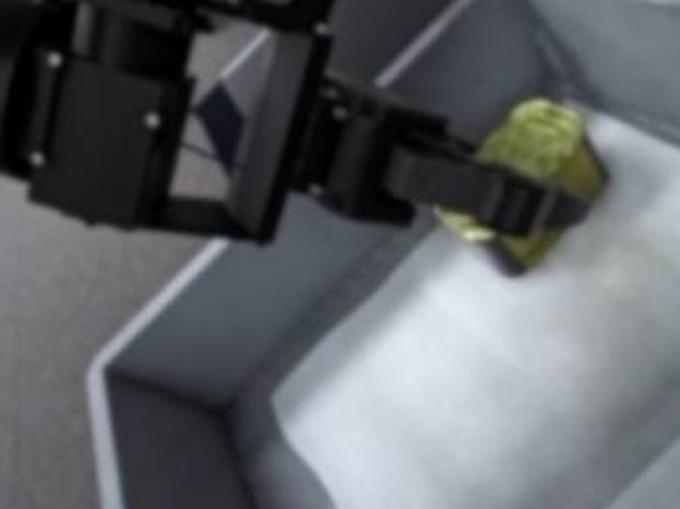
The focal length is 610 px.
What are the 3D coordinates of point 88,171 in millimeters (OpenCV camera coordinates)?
(-94, -32, 228)

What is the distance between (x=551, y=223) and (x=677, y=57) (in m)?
0.113

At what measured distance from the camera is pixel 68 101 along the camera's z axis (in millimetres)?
219

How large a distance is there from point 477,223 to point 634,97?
0.182m

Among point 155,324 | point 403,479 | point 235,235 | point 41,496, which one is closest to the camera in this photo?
point 235,235

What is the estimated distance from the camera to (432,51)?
1.264 feet

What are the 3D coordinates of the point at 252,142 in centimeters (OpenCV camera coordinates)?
(-3.9, -5.1, 27.2)

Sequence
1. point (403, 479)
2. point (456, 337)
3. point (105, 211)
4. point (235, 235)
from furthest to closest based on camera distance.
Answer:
point (456, 337) > point (403, 479) > point (235, 235) > point (105, 211)

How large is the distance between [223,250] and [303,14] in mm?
197

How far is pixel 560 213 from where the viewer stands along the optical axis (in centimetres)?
29.6

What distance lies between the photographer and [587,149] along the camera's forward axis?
34.6cm

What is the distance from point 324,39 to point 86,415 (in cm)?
195.4

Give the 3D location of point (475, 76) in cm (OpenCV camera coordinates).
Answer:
(9.5, -12.5, 41.2)

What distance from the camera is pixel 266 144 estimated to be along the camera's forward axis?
0.866 feet

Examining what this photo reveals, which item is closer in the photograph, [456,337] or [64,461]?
[456,337]

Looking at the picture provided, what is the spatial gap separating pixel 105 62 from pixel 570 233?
11.01 inches

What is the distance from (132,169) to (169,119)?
24 millimetres

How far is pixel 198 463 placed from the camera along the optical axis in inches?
15.94

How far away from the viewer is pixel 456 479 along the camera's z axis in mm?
336

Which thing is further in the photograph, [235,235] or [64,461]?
[64,461]

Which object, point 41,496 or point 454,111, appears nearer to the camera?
point 454,111

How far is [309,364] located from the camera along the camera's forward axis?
0.447 metres

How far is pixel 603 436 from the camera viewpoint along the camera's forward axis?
30.1cm
